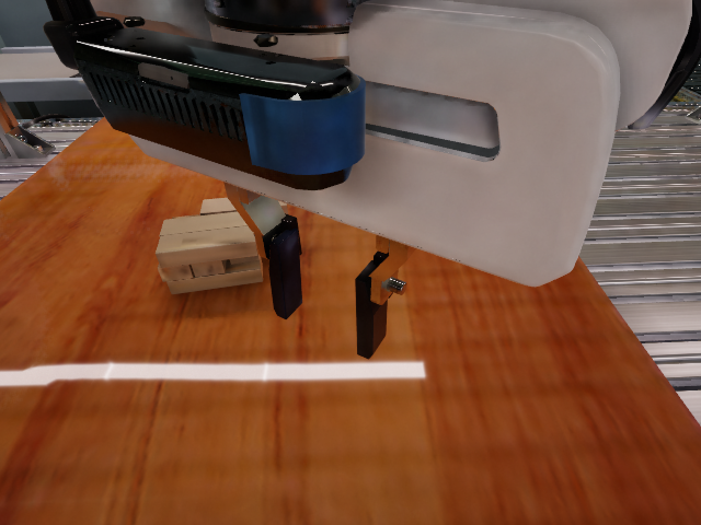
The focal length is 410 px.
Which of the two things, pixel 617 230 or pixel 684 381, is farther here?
pixel 617 230

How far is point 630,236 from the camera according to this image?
0.396 meters

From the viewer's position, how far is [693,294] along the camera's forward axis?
33.5 cm

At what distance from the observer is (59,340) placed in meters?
0.311

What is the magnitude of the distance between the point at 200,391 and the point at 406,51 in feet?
0.804

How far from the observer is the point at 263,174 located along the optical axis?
10.3 cm

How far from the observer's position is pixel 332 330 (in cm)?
31.1

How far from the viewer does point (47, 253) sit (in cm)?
39.5

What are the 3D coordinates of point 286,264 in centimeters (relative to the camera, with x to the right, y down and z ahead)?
(-3.3, 0.1, 21.5)

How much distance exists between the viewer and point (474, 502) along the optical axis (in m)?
0.216

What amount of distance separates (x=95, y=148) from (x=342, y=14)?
0.596 meters

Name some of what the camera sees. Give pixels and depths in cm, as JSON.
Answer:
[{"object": "long block", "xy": [215, 205], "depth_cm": 37.1}]

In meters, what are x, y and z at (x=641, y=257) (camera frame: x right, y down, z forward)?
(0.265, -0.004, 0.371)

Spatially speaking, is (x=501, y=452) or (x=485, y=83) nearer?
(x=485, y=83)

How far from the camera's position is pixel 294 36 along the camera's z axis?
0.112 m

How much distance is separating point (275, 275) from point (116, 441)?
14.4cm

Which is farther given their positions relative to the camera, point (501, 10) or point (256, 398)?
point (256, 398)

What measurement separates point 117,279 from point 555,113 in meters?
0.369
